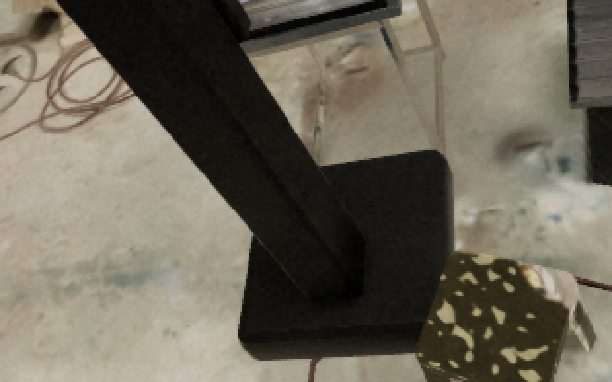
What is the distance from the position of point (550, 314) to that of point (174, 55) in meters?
0.90

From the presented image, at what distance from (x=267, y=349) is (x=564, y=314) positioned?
2.617ft

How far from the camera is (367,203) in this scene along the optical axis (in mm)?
2094

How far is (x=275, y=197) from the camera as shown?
157.9 centimetres

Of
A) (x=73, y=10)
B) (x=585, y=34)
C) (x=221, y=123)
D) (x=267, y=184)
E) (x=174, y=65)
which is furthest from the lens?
(x=585, y=34)

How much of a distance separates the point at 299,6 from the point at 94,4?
0.80 metres

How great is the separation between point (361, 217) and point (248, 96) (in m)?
0.73

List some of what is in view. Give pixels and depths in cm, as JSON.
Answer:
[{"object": "black box", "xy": [605, 71], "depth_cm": 181.3}, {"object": "spattered stool", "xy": [492, 336], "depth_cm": 154.8}, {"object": "beige frame stand", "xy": [435, 141], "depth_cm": 220.4}]

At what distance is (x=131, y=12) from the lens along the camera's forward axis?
1165 mm

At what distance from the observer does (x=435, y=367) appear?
1557 mm

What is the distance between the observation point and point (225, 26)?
54.88 inches

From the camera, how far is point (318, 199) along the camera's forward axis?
1.74 metres

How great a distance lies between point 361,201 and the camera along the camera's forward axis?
82.88 inches

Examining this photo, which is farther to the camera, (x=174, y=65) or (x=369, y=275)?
(x=369, y=275)

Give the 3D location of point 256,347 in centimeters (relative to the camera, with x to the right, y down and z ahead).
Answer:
(-13.3, 41.5, 200.7)

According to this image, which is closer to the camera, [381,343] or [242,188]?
[242,188]

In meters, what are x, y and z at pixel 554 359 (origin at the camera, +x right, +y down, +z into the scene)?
(0.476, 0.322, 1.478)

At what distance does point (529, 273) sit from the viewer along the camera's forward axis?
1.59 m
